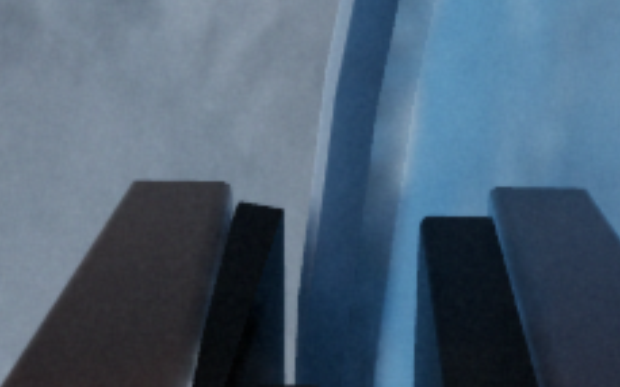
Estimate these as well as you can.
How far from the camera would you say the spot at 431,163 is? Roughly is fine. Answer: 0.07 meters
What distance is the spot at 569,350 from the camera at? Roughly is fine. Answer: 0.05 meters
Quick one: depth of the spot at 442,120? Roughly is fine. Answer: 0.07 meters
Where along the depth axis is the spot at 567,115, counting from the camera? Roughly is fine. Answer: 0.09 meters
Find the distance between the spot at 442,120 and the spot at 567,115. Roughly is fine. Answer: 0.02 meters
